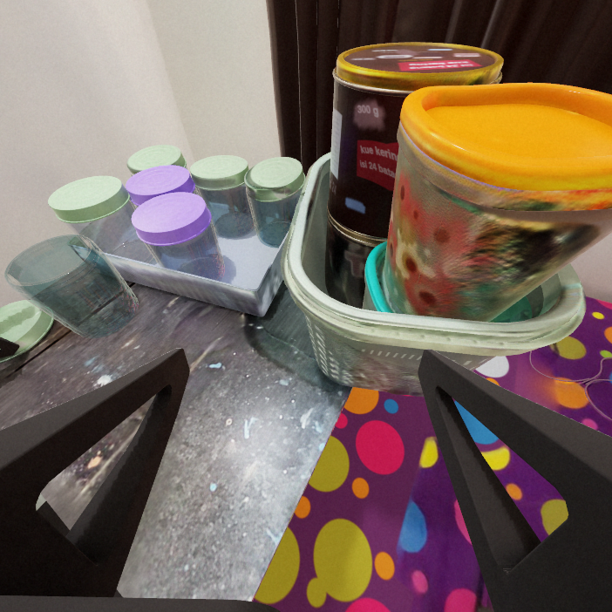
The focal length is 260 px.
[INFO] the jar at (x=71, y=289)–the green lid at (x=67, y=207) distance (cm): 12.8
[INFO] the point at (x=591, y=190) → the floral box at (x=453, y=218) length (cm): 4.6
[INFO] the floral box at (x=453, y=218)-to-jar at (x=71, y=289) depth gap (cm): 16.5
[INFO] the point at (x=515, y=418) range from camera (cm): 6.4
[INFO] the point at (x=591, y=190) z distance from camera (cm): 9.9
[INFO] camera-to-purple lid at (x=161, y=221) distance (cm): 31.6
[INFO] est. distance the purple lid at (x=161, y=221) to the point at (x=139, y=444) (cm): 29.9
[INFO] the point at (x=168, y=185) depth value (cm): 37.1
